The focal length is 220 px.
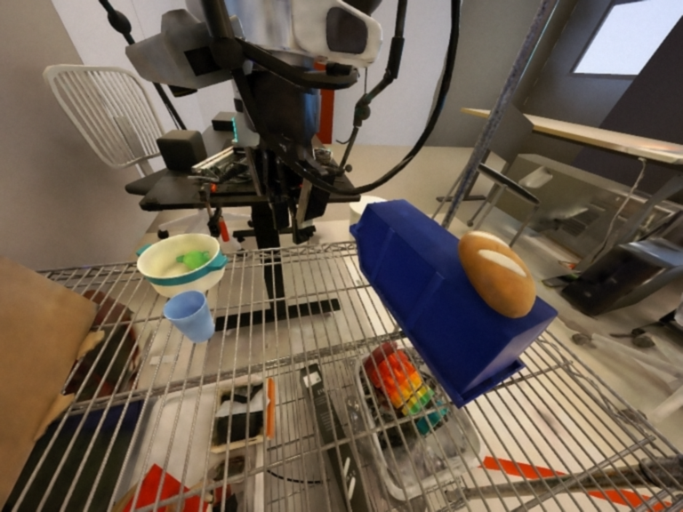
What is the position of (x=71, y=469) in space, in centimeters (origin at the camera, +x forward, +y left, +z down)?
(44.9, 55.9, 44.3)

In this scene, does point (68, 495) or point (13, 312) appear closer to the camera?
point (68, 495)

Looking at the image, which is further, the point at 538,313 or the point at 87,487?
the point at 87,487

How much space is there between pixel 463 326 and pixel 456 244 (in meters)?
0.142

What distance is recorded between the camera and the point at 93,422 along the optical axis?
20.51 inches

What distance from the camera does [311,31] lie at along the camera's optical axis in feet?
0.511

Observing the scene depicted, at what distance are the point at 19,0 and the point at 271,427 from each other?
199.0 cm

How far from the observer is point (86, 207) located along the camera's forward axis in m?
1.147

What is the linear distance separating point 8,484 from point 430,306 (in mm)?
484

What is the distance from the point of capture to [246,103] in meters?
0.103

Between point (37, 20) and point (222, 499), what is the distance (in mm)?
2008

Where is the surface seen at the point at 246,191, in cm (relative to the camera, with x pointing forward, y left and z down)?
(62.9, 27.5, -18.7)

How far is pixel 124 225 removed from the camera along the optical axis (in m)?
1.416

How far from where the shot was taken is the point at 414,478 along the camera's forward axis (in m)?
0.570

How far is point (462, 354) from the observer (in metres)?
0.279

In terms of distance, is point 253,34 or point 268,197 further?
point 268,197

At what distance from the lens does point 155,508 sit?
8.18 inches
